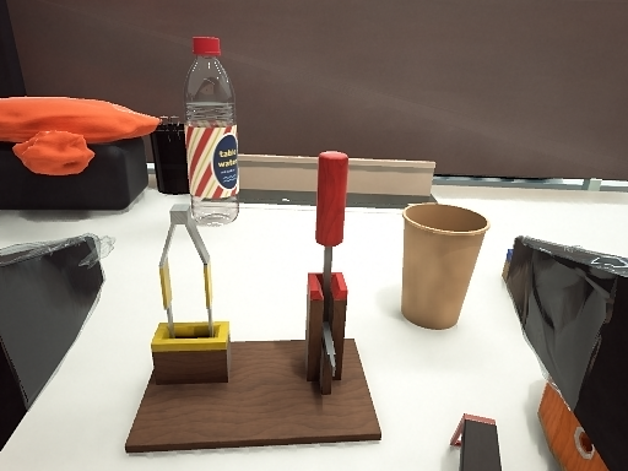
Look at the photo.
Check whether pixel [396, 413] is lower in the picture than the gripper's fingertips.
Yes
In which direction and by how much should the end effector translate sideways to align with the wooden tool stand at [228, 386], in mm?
Left 56mm
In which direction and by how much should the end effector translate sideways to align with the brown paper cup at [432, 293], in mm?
Right 100mm
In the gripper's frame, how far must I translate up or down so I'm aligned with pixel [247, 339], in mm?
Down 166mm
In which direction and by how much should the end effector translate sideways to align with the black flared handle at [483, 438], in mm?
Right 89mm
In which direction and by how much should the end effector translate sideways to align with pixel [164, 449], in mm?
Left 84mm
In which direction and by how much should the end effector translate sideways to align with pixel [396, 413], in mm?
Right 57mm
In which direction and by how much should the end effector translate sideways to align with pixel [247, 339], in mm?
Left 52mm
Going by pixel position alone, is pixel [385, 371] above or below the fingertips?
Below
